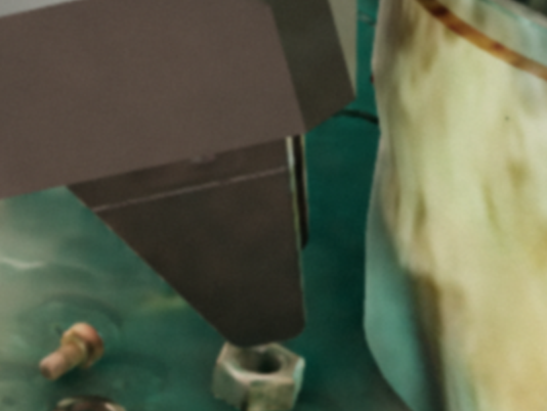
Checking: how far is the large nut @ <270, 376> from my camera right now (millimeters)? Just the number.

470

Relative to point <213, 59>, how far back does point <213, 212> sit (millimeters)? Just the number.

91

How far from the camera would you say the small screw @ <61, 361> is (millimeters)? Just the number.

471

